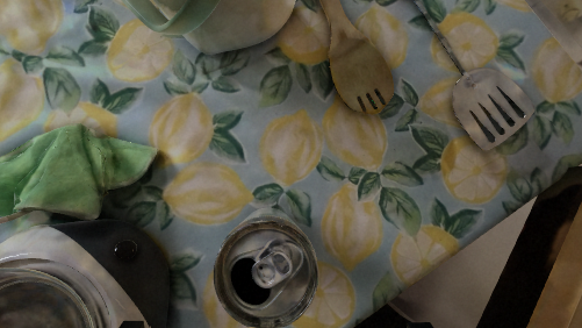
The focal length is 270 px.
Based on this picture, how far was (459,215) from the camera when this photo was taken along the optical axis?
31.0cm

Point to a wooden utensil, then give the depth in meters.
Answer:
(351, 56), 0.317 meters

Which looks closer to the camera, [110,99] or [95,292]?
[95,292]

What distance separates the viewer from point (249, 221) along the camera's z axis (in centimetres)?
15.0

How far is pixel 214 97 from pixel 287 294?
0.232 m

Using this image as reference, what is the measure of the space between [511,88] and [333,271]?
28.9 centimetres

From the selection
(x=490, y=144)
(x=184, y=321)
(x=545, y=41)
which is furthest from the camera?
(x=545, y=41)

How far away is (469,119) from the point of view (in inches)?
12.51

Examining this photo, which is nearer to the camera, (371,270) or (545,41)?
(371,270)

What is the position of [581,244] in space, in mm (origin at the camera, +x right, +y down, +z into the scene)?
(262, 73, 264)

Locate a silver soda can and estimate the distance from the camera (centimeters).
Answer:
(246, 272), 15.8 centimeters

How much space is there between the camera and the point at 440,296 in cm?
104.9

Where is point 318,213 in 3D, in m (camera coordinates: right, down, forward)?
(0.029, 0.054, 0.298)

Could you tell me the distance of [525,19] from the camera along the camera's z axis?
1.135 ft

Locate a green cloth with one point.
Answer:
(84, 169)

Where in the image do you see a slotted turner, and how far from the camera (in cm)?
(480, 78), 32.8 cm

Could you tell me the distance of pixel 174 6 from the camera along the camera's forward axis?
201mm

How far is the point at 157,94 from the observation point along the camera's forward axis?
29.8cm

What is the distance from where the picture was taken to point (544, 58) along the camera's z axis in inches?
13.43

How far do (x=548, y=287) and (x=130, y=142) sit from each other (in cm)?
43.4

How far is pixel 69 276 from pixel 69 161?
103 mm
